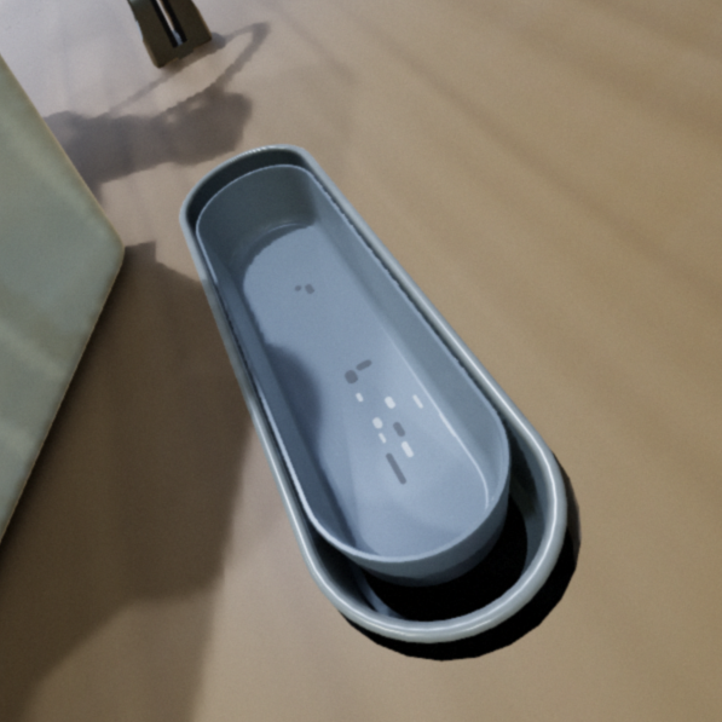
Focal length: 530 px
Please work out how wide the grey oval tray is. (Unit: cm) 6.5 cm
